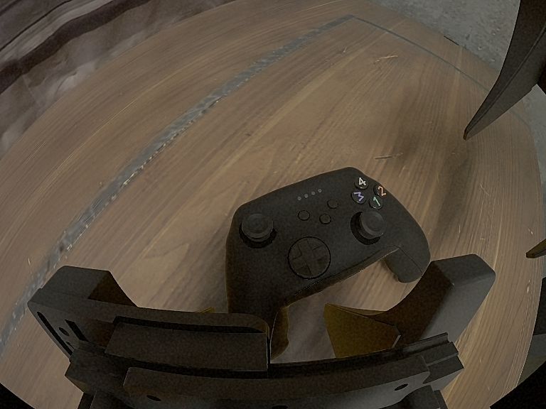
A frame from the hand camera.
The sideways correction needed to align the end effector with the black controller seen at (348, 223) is 4.9 cm to the right.
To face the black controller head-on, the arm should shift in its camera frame up.
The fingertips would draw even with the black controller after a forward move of 1.6 cm.
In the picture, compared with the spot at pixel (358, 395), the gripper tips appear higher.
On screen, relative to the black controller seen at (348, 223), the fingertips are lower.
